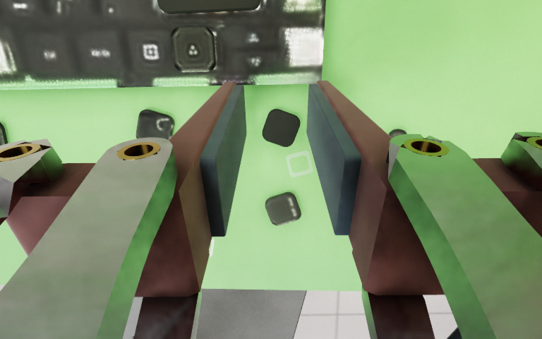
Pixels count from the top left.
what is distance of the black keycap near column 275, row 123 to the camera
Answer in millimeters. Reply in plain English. The depth of the black keycap near column 275, row 123 is 125 mm.
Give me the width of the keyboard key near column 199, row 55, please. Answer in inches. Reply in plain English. The keyboard key near column 199, row 55 is roughly 0.7 in across.
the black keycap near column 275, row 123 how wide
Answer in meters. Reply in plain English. For the black keycap near column 275, row 123, the width is 0.015 m.
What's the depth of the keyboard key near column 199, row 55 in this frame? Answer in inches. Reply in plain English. From where the picture was taken, the keyboard key near column 199, row 55 is about 4.4 in away.
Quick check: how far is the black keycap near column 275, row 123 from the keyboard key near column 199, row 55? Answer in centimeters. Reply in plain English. The vector from the black keycap near column 275, row 123 to the keyboard key near column 199, row 55 has a length of 4.2 cm.
